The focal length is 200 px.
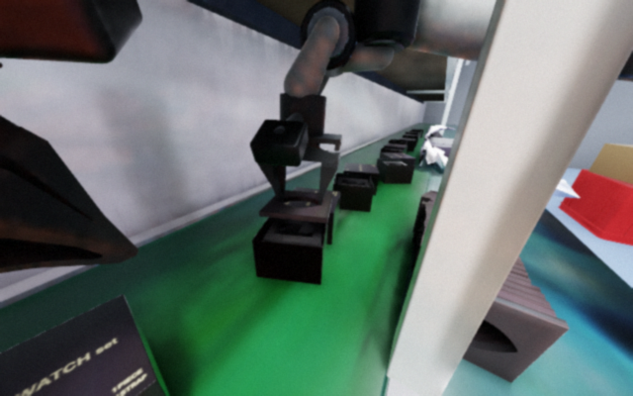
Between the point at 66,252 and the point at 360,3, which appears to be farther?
the point at 360,3

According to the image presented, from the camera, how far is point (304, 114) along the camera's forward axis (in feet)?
0.74

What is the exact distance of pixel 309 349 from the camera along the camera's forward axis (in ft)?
0.67

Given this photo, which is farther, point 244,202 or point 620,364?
point 244,202

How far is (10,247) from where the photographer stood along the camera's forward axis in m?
0.10

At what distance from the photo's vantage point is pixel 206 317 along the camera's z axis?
0.762 feet

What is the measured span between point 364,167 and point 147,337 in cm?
55.4

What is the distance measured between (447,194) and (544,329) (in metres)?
0.14

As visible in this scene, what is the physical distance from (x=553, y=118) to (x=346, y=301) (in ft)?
0.81

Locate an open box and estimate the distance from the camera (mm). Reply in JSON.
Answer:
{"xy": [352, 203], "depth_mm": 477}

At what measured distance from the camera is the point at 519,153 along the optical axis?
0.09 m

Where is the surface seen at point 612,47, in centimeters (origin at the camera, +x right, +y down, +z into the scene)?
(10.3, -5.3, 7.0)

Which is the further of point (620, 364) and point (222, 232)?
point (222, 232)

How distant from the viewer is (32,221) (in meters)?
0.07

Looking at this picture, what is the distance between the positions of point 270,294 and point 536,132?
281mm

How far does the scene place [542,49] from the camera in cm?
7.8

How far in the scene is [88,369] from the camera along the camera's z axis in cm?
12.8

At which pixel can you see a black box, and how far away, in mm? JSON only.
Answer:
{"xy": [288, 261], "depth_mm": 267}

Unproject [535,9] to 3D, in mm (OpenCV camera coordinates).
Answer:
(82, -71, 75)

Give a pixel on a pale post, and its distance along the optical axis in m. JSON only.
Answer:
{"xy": [502, 147], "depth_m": 0.093}
